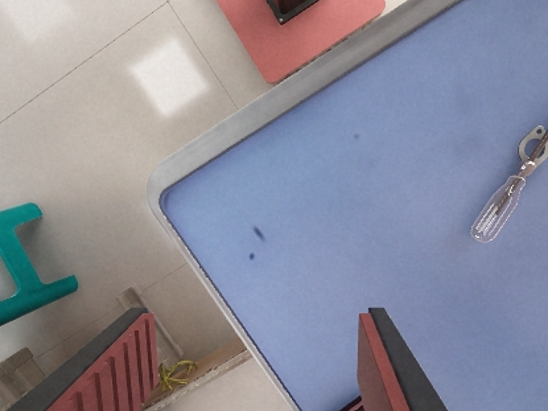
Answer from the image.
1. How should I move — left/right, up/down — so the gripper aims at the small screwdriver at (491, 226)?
right 134 mm / up 8 mm
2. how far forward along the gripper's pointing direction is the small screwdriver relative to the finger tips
87 mm
